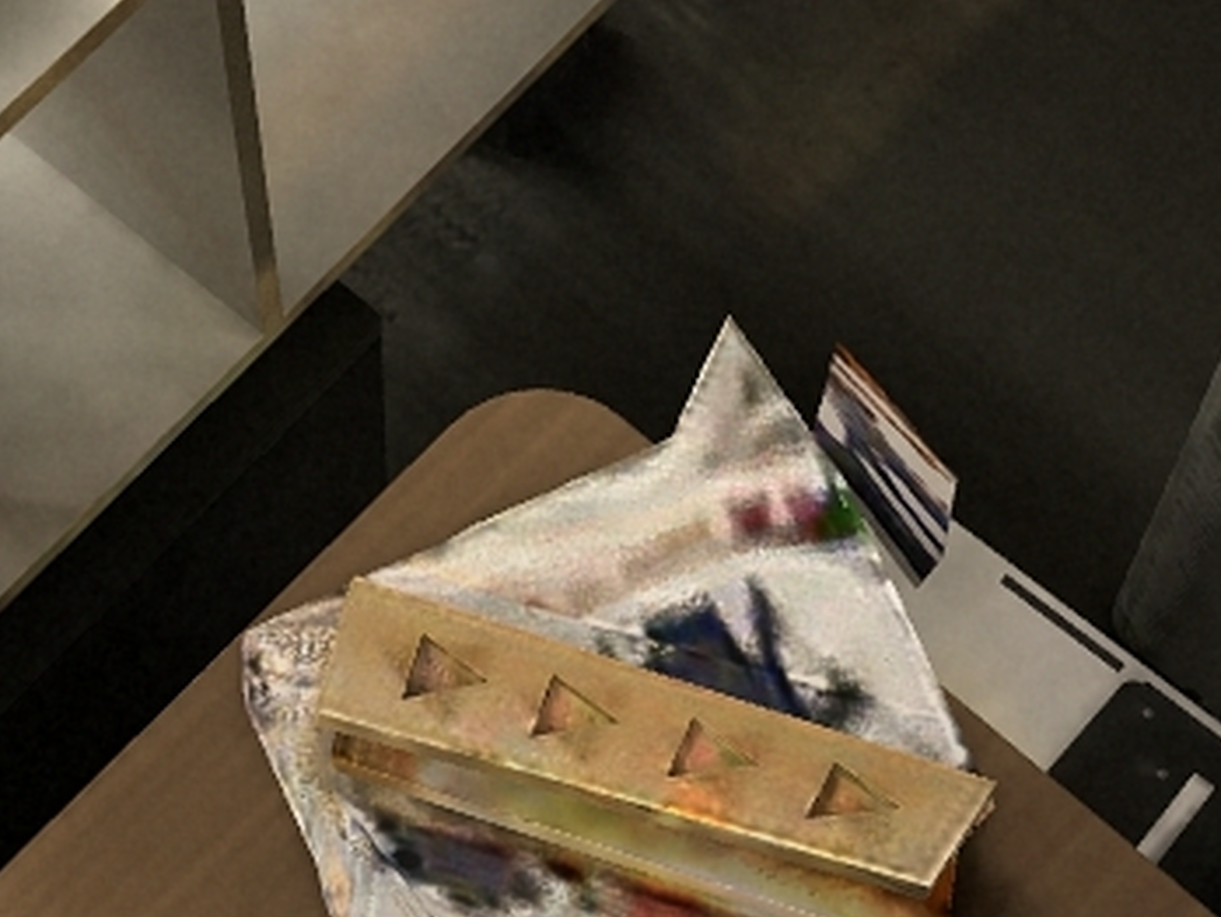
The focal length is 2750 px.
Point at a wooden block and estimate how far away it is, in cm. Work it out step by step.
Pixel: (694, 817)
Edges: (325, 669), (955, 871)
Size in the image = √((955 − 325)² + (871 − 669)²) = 662 px
Real size ≈ 20.4 cm
Depth = focal length × real size / size in the image = 2750 × 20.4 / 662 = 84.7 cm
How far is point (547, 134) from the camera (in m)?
1.807
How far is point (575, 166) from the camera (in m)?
1.798
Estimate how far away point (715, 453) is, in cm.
94.0
